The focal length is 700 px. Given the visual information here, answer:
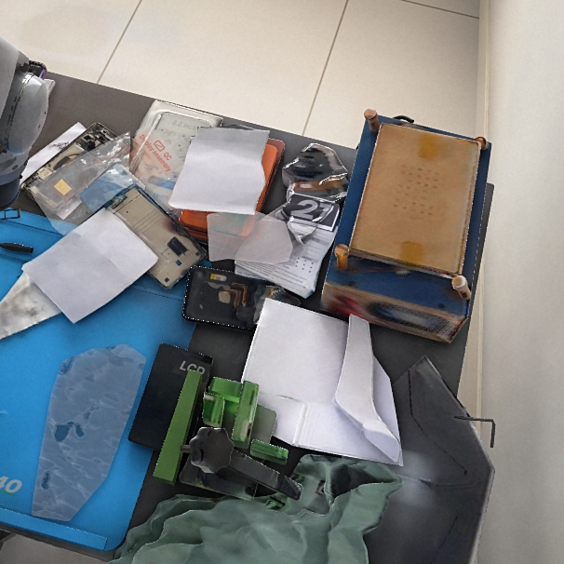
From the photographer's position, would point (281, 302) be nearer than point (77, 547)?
No

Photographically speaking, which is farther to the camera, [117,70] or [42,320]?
[117,70]

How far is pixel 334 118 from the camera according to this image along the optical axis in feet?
6.615

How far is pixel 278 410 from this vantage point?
0.802 metres

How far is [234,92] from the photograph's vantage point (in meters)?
2.044

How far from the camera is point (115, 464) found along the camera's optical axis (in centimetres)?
78.0

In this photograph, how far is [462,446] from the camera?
80.8cm

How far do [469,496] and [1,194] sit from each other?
0.609 meters

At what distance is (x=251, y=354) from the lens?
0.833m

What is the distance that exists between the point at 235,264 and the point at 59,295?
219mm

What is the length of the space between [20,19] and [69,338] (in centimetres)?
164.8

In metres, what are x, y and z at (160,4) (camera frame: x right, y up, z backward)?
(-0.379, 0.867, -2.193)

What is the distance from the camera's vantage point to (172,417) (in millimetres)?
764

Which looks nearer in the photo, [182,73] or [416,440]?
[416,440]

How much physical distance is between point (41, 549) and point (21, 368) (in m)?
0.805

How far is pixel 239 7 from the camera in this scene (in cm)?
220.1

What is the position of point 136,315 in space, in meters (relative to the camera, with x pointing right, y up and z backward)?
(-0.179, -0.042, -0.863)
